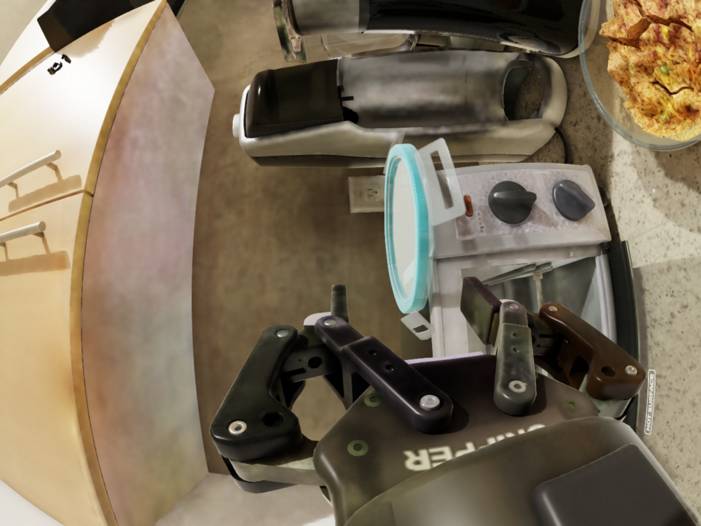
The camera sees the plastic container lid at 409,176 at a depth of 0.229 metres.
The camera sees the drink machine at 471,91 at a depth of 0.373 metres.
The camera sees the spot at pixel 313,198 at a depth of 0.565 metres.
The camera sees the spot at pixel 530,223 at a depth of 0.226 metres.
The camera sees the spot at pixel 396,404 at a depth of 0.075 metres.
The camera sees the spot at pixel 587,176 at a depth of 0.226 metres.
